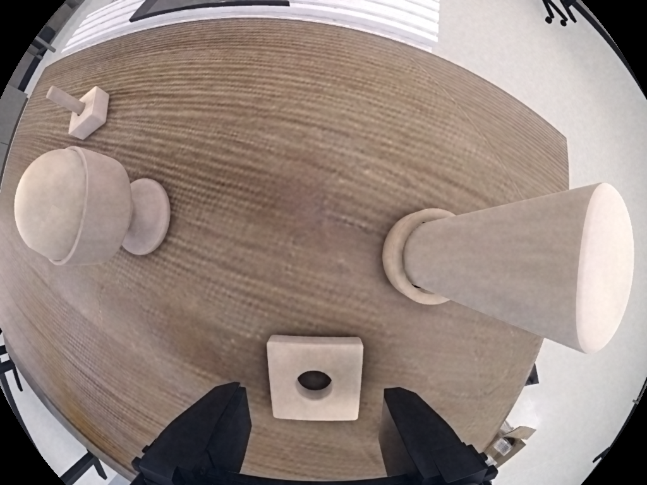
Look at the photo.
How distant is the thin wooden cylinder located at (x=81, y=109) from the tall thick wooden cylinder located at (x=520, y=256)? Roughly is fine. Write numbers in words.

twenty-three centimetres

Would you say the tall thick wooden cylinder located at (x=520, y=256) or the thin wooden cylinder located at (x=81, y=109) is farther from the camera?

the thin wooden cylinder

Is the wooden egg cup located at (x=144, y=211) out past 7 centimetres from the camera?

yes

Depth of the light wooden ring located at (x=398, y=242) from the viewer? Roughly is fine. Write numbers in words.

nine centimetres

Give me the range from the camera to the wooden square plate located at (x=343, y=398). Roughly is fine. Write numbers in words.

ten centimetres

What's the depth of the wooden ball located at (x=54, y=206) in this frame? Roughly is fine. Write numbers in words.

four centimetres

